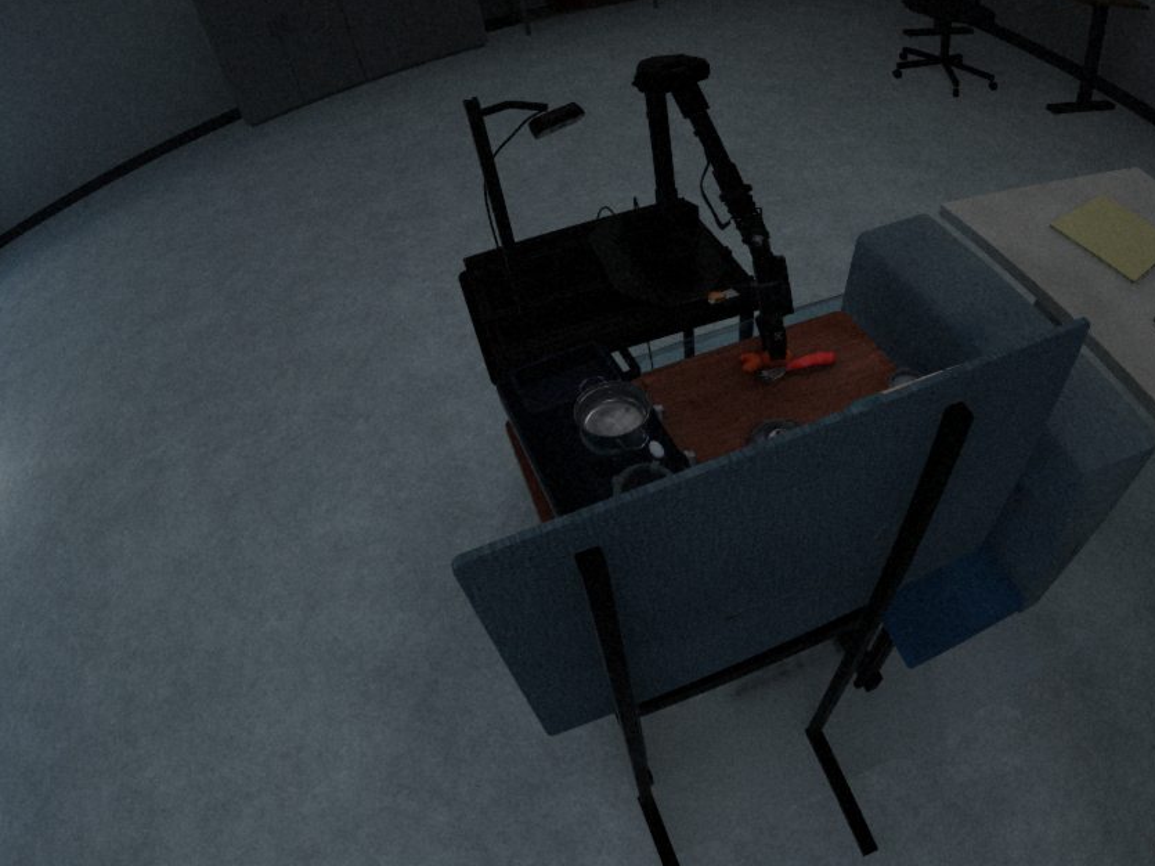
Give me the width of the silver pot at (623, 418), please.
9.9cm.
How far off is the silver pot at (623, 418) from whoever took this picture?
92.2cm.
